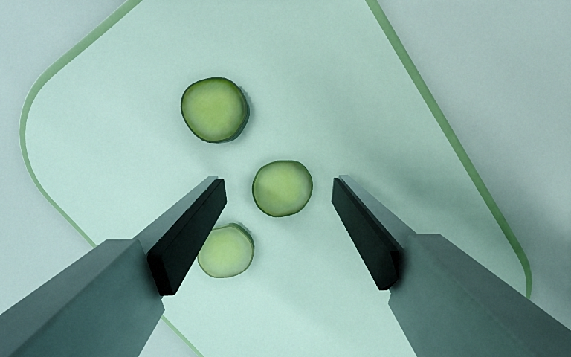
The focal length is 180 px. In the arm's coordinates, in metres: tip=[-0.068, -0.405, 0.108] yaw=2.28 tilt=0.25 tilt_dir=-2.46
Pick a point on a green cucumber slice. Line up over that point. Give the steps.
Green cucumber slice: at (284, 178)
Spot straight below the gripper: (279, 184)
Gap right in the image ≈ 0.003 m
Gap up in the image ≈ 0.004 m
Image right, in the arm's axes = (cos(yaw), sin(yaw)) = (cos(2.28), sin(2.28)) = (-0.651, 0.759)
Image up, in the arm's axes = (-sin(yaw), cos(yaw)) = (-0.759, -0.651)
Move = gap right × image right + gap up × image up = 0.003 × (-0.651, 0.759) + 0.004 × (-0.759, -0.651) = (-0.005, 0.000) m
Target = tip + move = (-0.068, -0.405) + (-0.005, 0.000) = (-0.073, -0.405) m
Distance to move = √((-0.005)² + 0.000²) = 0.005 m
Lined up to begin with (within 0.02 m)? 0.005 < 0.02, so yes
